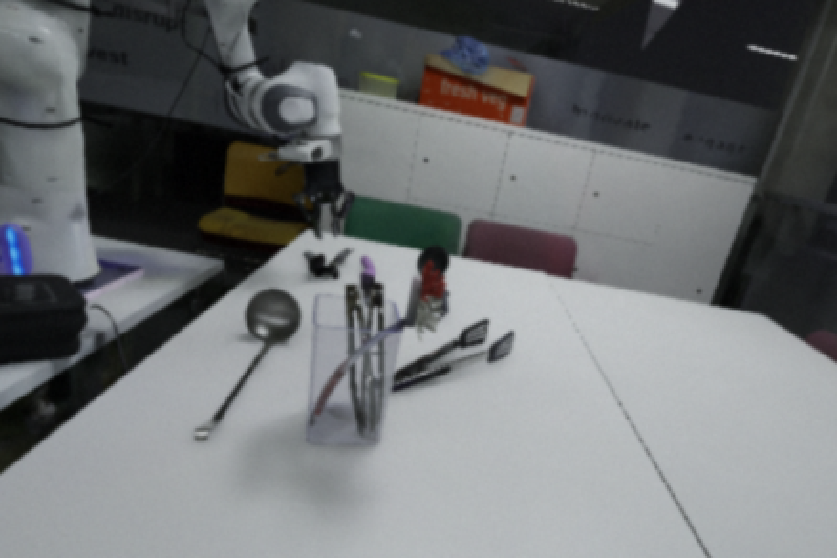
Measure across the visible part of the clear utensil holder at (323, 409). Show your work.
Real size ≈ 22.1 cm
Opposite edges: (340, 296), (340, 472)
Apparent size = 472 - 296 = 176 px
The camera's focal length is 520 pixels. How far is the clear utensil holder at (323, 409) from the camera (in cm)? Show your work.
Depth = focal length × real size / apparent size = 520 × 22.1 / 176 = 65.3 cm
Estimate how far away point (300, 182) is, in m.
2.607
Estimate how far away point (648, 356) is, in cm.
116.5
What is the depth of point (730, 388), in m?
1.085
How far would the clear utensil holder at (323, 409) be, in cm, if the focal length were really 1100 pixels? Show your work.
Depth = focal length × real size / apparent size = 1100 × 22.1 / 176 = 138.1 cm
